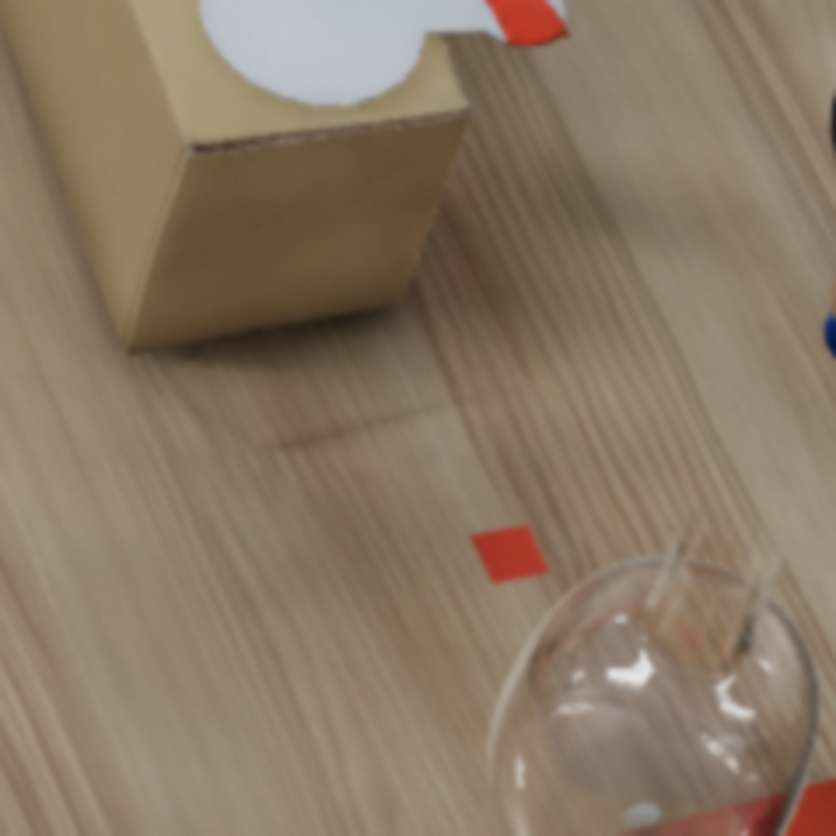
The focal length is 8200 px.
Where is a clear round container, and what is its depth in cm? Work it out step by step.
Position in the image: (596, 722)
Endpoints: (511, 669), (814, 669)
Apparent size = 814 - 511 = 303 px
Physical size ≈ 9.1 cm
Depth = focal length * physical size / apparent size = 8200 * 9.1 / 303 = 246.3 cm
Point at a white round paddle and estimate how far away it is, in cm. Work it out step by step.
Position in the image: (334, 50)
Endpoints: (199, 15), (566, 15)
Apparent size = 566 - 199 = 367 px
Physical size ≈ 11.8 cm
Depth = focal length * physical size / apparent size = 8200 * 11.8 / 367 = 263.7 cm
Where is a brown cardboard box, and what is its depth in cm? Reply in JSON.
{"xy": [169, 159], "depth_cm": 252.5}
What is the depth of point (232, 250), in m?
2.560
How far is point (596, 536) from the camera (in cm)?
257.6
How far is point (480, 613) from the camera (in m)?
2.551
